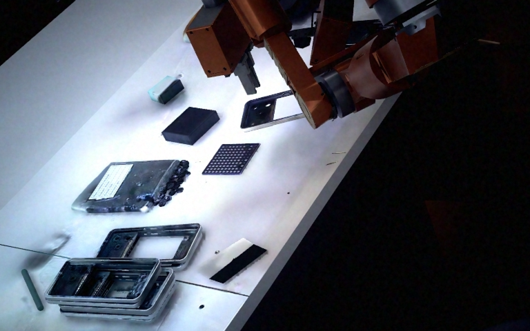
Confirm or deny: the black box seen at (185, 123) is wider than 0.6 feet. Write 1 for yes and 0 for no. 0
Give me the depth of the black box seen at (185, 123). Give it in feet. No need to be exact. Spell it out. Five feet.
